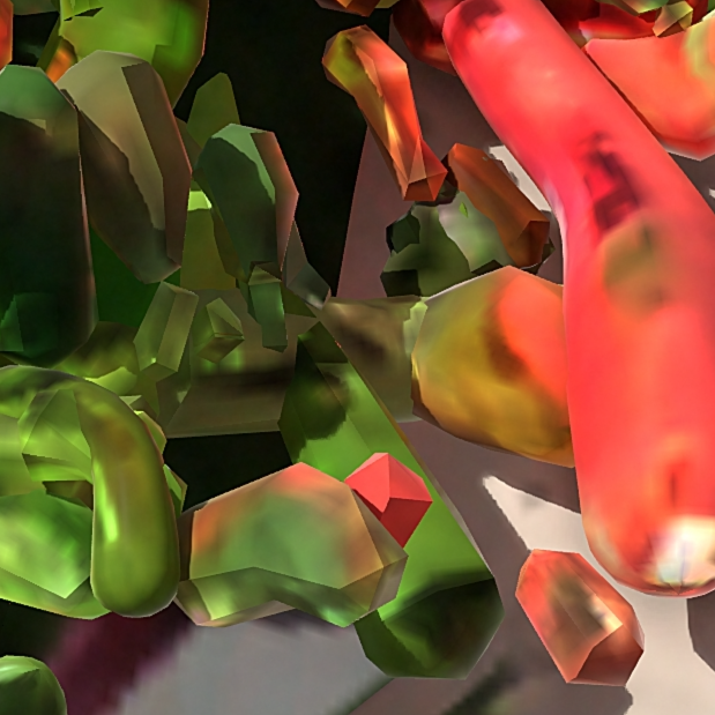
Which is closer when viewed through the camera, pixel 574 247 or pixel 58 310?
pixel 58 310

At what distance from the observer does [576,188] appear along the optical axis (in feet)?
1.178

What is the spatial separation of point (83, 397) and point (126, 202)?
0.033 m

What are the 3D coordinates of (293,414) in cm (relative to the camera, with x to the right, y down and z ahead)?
(-0.8, 0.7, 34.7)

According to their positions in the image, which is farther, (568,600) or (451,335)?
(451,335)

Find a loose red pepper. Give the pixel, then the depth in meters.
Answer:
(638, 252), 0.342 meters

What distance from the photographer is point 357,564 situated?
0.948 feet

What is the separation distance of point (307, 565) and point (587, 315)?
2.73 inches

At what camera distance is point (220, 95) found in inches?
15.06

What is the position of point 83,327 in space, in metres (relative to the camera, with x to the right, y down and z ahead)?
(-0.033, -0.004, 0.329)

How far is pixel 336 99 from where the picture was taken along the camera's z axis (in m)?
0.400

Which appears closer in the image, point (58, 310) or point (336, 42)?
point (58, 310)

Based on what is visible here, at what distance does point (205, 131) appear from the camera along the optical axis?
0.372 metres

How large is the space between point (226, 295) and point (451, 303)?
30mm

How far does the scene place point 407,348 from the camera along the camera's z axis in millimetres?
360

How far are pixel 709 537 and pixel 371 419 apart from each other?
0.150 ft

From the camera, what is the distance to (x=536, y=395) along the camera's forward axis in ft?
1.137

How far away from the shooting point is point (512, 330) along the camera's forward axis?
351mm
